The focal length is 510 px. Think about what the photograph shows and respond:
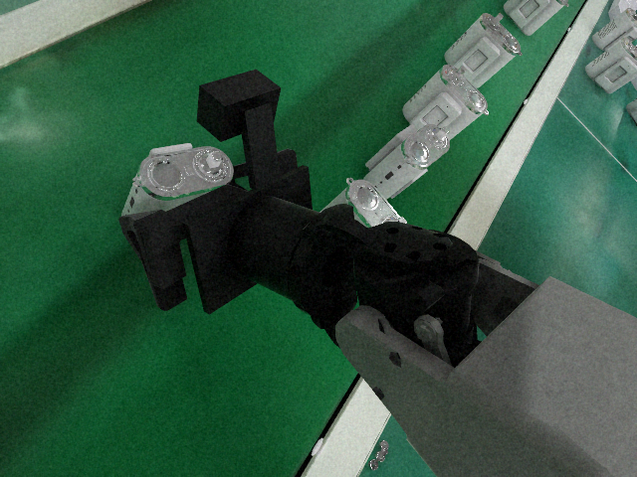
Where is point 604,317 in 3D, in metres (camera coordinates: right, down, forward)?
(0.127, 0.035, 0.226)

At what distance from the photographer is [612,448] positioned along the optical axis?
17.7cm

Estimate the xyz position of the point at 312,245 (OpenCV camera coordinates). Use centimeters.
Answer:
(-0.4, 0.4, 27.7)

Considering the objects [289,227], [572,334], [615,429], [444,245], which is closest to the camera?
[615,429]

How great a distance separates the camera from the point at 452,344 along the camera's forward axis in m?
0.252

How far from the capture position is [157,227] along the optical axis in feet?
0.984

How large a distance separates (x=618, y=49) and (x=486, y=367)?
94.1cm

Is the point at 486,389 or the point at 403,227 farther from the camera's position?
the point at 403,227

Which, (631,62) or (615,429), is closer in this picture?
(615,429)

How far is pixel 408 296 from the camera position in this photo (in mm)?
227

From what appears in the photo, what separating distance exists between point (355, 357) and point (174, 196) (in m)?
0.194

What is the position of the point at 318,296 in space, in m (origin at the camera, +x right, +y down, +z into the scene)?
(0.000, 0.034, 0.297)

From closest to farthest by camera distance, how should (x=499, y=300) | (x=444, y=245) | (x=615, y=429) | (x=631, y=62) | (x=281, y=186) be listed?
(x=615, y=429) → (x=444, y=245) → (x=499, y=300) → (x=281, y=186) → (x=631, y=62)

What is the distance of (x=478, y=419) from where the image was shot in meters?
0.200

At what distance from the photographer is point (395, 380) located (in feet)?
0.754

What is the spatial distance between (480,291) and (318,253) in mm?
92

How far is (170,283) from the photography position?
12.78 inches

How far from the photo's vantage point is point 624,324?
22.4cm

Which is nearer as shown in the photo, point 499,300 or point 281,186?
point 499,300

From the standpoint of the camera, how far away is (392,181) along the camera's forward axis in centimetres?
53.8

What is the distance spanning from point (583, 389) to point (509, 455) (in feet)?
0.125

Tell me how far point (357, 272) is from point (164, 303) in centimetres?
14.9

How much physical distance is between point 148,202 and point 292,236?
138 mm
